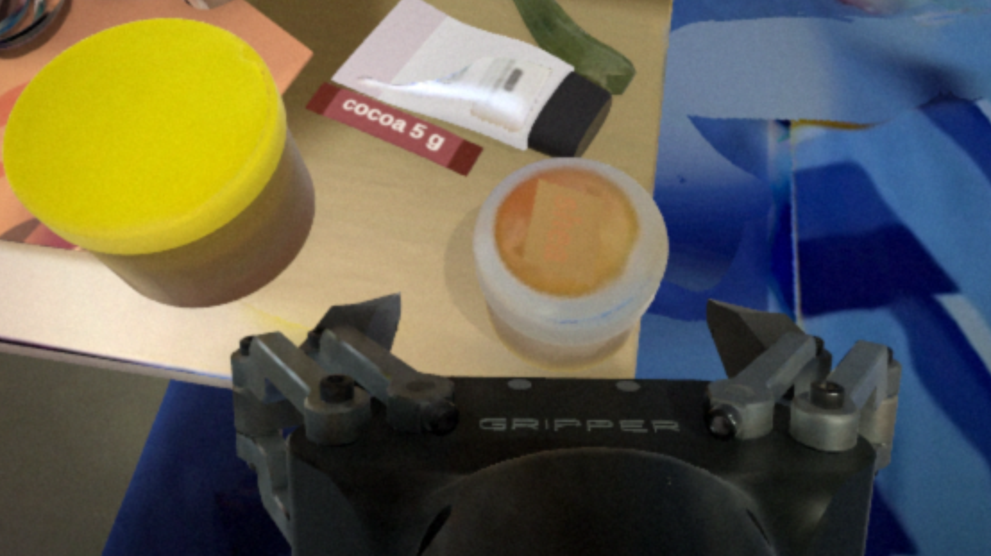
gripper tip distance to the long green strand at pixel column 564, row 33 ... 18 centimetres
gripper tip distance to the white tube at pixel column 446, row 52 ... 18 centimetres
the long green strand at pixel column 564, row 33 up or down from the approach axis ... up
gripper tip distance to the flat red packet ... 14 centimetres
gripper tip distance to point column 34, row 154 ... 18 centimetres
